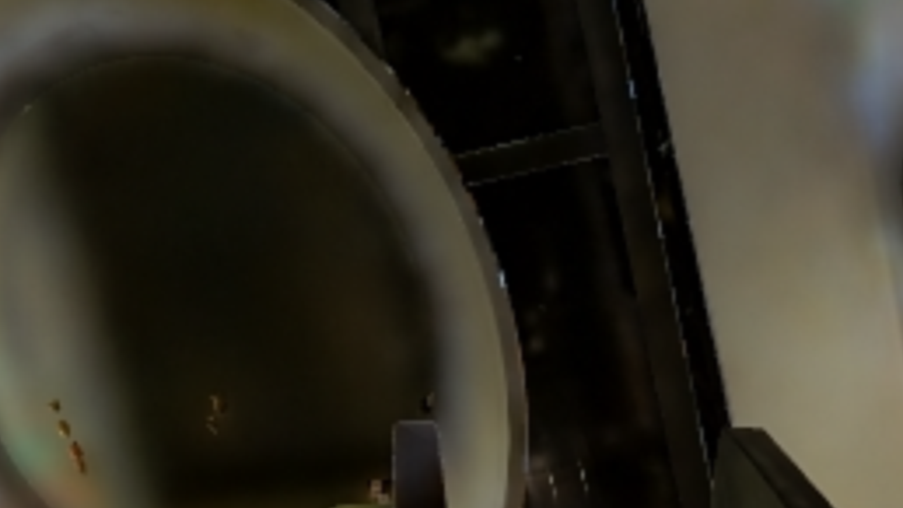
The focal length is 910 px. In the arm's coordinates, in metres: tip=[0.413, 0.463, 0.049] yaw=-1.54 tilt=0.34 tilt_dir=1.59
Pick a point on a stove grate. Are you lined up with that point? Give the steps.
Stove grate: pixel (610, 50)
Going straight down, the gripper lands at: (651, 291)
Error right in the image ≈ -0.013 m
Error up in the image ≈ 0.074 m
Image right, in the arm's axes = (cos(yaw), sin(yaw)) = (cos(-1.54), sin(-1.54)) = (0.031, -1.000)
Image up, in the arm's axes = (-sin(yaw), cos(yaw)) = (1.000, 0.031)
Move = error right * image right + error up * image up = -0.013 * (0.031, -1.000) + 0.074 * (1.000, 0.031) = (0.074, 0.015) m
Target = tip + move = (0.413, 0.463) + (0.074, 0.015) = (0.487, 0.478) m
Length of the move = sqrt(0.074^2 + 0.015^2) = 0.076 m
Lined up (within 0.02 m)? 0.076 >= 0.02, so no
